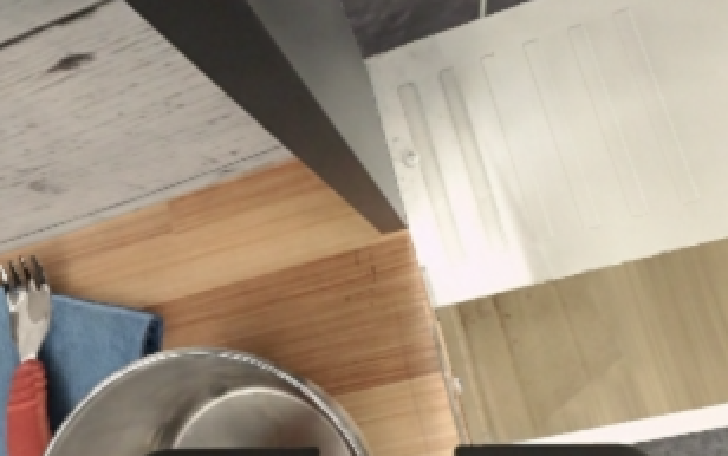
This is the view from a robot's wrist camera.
(1) I'd like the distance from the camera to the surface at (76, 365). Give it in cm.
Solution: 22.3 centimeters
(2) I'd like the distance from the camera to the surface at (719, 443). Give it in cm.
Solution: 67.5 centimeters
(3) I'd like the distance from the camera to the fork at (34, 438). Give it in cm.
Solution: 20.4 centimeters
(4) I'd like the distance from the camera to the surface at (74, 322). Give it in cm.
Solution: 22.6 centimeters
(5) I'd like the distance from the camera to the surface at (270, 339). Give it in cm.
Solution: 21.4 centimeters
(6) I'd like the distance from the camera to the surface at (31, 246). Give it in cm.
Solution: 24.8 centimeters
(7) From this vantage point, how far off is the surface at (91, 383) (cm)?
Solution: 22.0 centimeters
(8) I'd like the distance from the camera to the surface at (343, 331). Give it in cm.
Solution: 20.8 centimeters
